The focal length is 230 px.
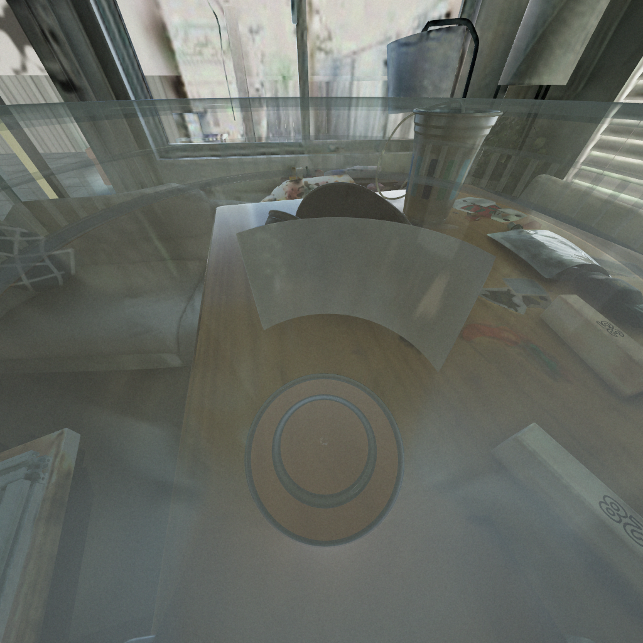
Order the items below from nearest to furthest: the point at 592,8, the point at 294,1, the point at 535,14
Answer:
1. the point at 592,8
2. the point at 535,14
3. the point at 294,1

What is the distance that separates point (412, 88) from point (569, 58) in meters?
0.59

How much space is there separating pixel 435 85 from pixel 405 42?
0.22 m

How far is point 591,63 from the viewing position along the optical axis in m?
1.03

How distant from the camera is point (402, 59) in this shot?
1079mm

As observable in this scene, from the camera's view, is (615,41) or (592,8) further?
(615,41)

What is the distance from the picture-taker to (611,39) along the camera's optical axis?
962 mm

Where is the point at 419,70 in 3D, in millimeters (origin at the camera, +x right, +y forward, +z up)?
(450, 1074, 1156)

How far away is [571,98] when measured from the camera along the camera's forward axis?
3.659 ft

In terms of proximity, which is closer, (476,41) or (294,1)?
(476,41)

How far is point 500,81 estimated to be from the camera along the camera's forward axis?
1.10 m

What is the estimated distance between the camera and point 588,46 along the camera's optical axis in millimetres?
1036

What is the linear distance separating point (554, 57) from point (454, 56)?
15.04 inches

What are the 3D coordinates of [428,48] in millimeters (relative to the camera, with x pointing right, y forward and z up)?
(468, 1019, 1196)

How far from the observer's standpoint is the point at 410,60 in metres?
1.06

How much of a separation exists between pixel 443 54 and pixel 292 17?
2.551ft

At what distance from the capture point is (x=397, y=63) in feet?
3.62

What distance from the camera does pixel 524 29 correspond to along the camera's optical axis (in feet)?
3.17

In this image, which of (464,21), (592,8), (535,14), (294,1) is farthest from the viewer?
(294,1)

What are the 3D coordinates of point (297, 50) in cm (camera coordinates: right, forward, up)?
(-12.7, 125.9, 146.4)

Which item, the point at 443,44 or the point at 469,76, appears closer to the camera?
the point at 443,44

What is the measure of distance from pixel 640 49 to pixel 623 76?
0.227 feet

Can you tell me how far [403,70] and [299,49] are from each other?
23.57 inches
